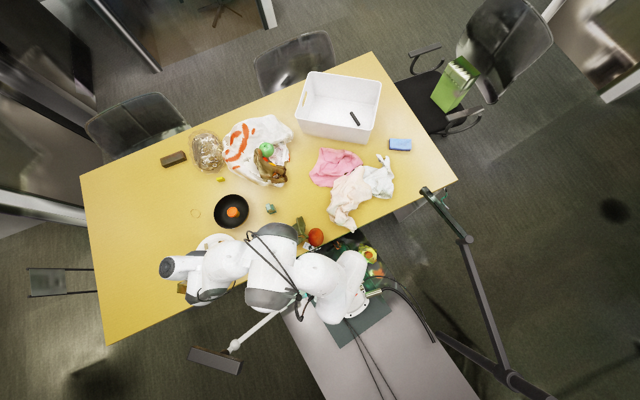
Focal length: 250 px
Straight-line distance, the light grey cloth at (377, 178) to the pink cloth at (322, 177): 0.27 m.
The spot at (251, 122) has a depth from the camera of 1.23 m.
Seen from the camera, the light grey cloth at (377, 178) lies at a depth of 1.19 m.
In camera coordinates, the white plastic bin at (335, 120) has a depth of 1.35 m.
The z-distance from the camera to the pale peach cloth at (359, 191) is 1.16 m.
